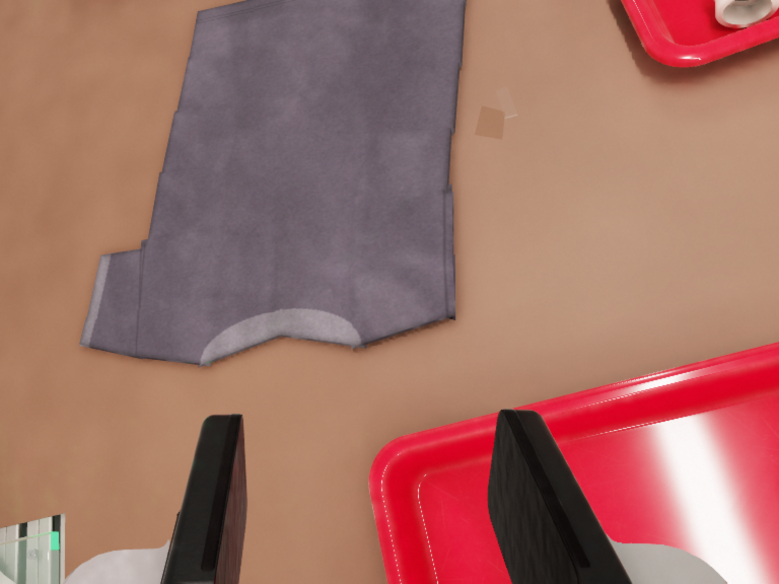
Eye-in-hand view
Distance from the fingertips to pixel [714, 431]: 17 inches.
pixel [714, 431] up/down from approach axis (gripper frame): Down 8 inches.
